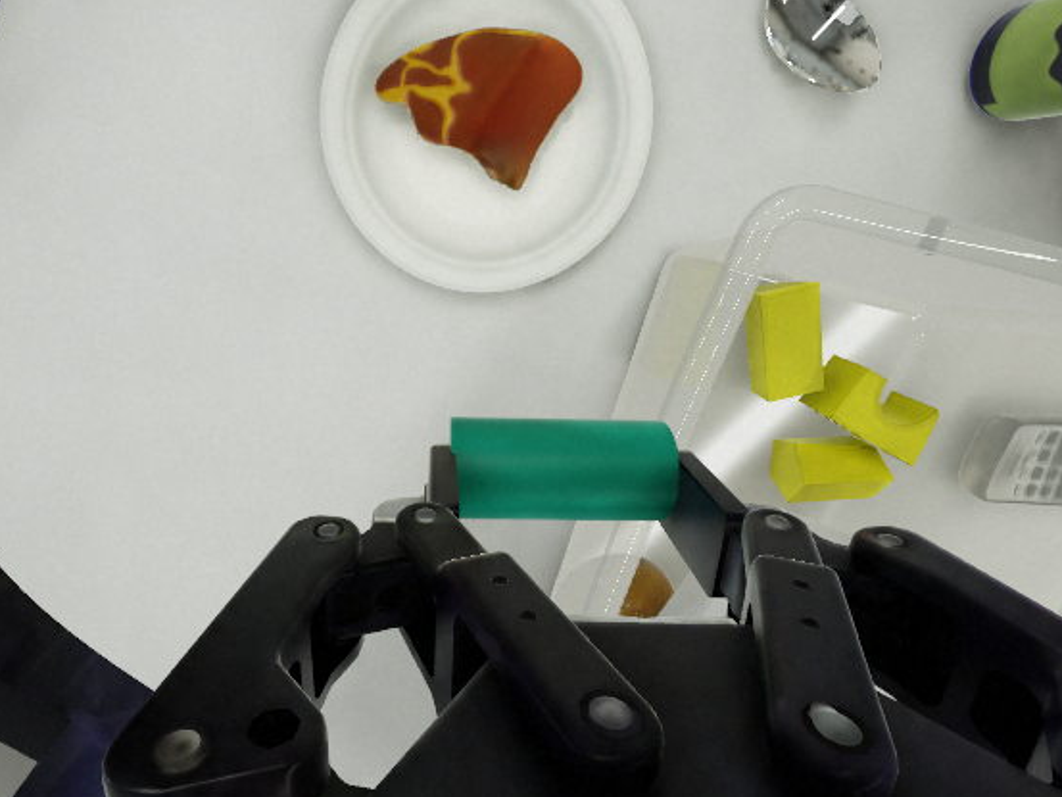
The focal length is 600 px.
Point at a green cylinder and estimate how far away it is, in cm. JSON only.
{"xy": [521, 471], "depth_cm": 15.3}
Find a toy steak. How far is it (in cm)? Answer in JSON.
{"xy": [509, 112], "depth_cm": 27.5}
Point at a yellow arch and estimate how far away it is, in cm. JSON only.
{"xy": [853, 413], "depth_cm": 30.6}
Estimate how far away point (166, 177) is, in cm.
29.6
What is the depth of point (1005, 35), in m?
0.265
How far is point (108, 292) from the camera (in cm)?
31.4
